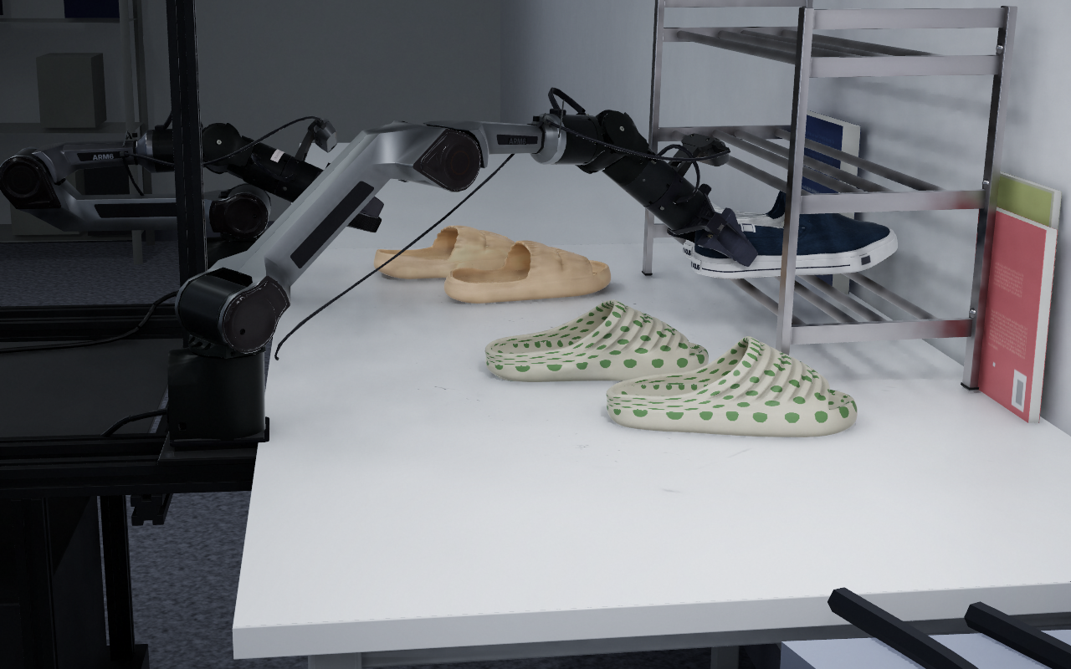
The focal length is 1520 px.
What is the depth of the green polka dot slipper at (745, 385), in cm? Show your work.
Real span: about 21.5 cm
Opposite edges: (623, 380), (833, 390)
Span in the image = sqrt((833 - 623)^2 + (390 - 380)^2) = 210 px
Distance from the camera = focal length * real span / span in the image = 1520 * 21.5 / 210 = 155.6 cm
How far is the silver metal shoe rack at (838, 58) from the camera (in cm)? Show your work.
Real span: about 35.0 cm
Opposite edges: (801, 344), (835, 9)
Span in the image = sqrt((835 - 801)^2 + (344 - 9)^2) = 337 px
Distance from the camera = focal length * real span / span in the image = 1520 * 35.0 / 337 = 157.9 cm
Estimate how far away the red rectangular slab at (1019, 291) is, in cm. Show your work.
Real span: about 20.3 cm
Opposite edges: (1008, 409), (1026, 218)
Span in the image = sqrt((1026 - 1008)^2 + (409 - 218)^2) = 192 px
Distance from the camera = focal length * real span / span in the image = 1520 * 20.3 / 192 = 160.7 cm
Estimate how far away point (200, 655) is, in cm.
270.0
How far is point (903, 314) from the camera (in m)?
1.97
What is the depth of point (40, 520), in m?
1.54
